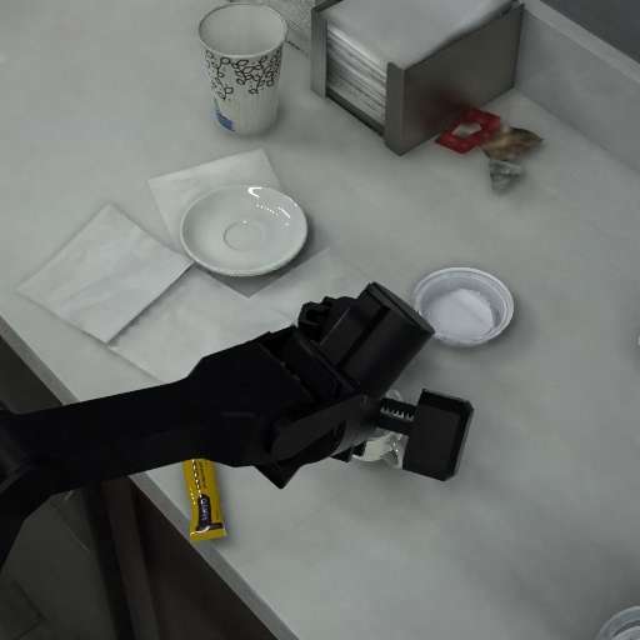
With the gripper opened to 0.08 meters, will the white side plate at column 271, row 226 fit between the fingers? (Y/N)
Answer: N.
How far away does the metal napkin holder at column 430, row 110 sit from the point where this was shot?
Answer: Approximately 1.42 meters.
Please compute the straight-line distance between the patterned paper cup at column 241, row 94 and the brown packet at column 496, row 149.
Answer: Approximately 0.26 meters.
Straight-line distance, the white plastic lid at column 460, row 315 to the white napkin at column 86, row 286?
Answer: Approximately 0.35 meters.
